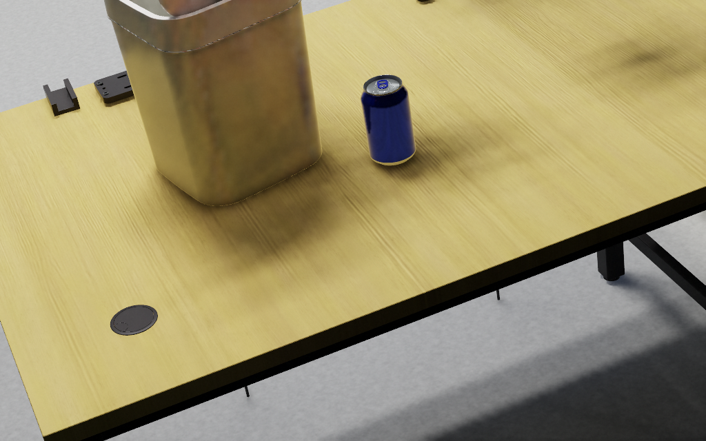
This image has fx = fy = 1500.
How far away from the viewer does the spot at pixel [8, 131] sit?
It's roughly 2.28m from the lens.
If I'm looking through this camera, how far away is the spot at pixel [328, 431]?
It's about 2.72m away.
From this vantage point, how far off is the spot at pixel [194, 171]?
The spot at pixel [194, 171] sits about 2.00m away.
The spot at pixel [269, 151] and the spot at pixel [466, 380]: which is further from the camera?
The spot at pixel [466, 380] lies farther out.
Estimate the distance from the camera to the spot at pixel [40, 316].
The spot at pixel [40, 316] sits about 1.87m away.
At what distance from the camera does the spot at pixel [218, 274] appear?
It's roughly 1.89m from the lens.
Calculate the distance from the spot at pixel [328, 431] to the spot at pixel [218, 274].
Close to 0.90m.
